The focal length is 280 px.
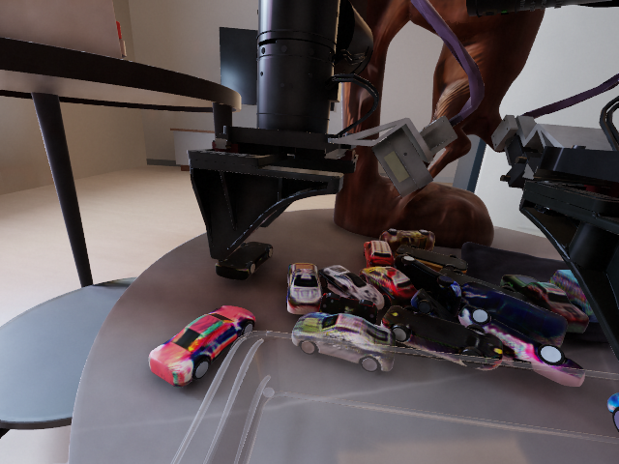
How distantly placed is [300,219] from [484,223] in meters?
0.262

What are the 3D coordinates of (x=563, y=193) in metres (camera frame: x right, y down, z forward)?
(0.109, -0.016, 0.121)

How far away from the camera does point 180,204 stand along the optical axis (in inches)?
79.00

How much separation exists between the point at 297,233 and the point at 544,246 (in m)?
0.360

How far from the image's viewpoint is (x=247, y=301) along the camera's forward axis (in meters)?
0.233

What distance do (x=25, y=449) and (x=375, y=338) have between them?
659 mm

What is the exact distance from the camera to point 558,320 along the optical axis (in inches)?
7.52

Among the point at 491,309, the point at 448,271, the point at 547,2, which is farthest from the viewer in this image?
the point at 448,271

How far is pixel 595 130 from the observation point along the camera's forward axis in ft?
0.535

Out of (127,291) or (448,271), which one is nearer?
(127,291)

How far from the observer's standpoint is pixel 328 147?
190mm

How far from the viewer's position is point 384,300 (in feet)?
0.770

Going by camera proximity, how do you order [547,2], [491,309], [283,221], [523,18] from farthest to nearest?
[283,221], [523,18], [491,309], [547,2]

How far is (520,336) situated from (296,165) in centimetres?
22.1

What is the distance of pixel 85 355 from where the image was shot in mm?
478

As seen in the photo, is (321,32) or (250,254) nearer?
(321,32)

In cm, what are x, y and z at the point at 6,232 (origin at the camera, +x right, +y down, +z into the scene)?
(-141.7, 0.2, 132.7)

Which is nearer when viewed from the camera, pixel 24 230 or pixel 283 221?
pixel 283 221

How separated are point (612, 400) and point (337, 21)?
9.91 inches

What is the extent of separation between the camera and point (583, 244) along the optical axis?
4.62 inches

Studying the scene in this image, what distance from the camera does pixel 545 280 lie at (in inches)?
11.46

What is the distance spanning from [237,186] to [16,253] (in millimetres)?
1457

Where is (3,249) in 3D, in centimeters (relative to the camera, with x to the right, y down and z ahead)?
(-124.5, 7.3, 115.5)
